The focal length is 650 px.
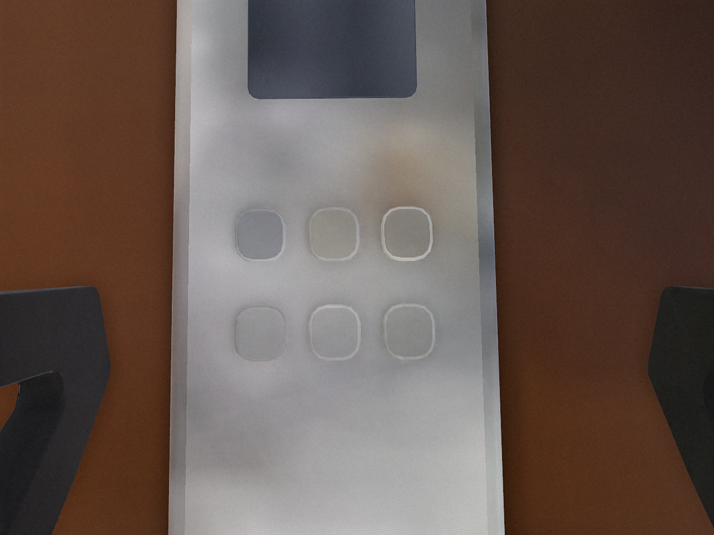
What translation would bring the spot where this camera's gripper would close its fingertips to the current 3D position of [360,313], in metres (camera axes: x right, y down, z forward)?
(-0.003, -0.002, 0.010)

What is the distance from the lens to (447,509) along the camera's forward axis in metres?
0.103

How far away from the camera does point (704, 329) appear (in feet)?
0.266

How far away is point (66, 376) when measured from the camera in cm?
8.2

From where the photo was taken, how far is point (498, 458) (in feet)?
0.340

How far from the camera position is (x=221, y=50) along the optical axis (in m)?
0.110

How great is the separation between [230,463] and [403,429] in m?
0.028

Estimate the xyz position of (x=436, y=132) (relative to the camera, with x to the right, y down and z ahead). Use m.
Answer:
(0.013, -0.023, 0.109)

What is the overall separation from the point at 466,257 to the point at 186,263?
0.046 meters

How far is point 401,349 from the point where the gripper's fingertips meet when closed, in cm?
1.0

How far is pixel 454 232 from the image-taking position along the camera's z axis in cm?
10.7

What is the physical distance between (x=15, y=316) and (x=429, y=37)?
0.255 ft

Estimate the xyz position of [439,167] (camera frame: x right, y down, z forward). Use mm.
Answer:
(14, -17, 108)

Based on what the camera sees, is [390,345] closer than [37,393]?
No

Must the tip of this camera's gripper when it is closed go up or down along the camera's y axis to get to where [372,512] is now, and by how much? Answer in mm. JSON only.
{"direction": "down", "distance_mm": 30}

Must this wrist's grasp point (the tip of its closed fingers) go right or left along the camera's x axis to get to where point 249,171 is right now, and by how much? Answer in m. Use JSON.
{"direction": "left", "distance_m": 0.021}

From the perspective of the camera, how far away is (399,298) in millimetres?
106

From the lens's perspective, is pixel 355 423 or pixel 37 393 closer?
pixel 37 393

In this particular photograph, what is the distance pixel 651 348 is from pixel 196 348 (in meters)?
0.070

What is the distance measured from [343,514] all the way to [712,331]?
0.060 meters

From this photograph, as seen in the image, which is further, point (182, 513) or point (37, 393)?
point (182, 513)

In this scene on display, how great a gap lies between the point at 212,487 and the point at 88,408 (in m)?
0.025

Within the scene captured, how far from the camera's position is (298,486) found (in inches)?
4.04

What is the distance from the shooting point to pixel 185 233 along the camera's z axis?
0.350 ft

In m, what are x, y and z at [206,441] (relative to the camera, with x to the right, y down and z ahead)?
(-0.024, 0.028, 0.103)
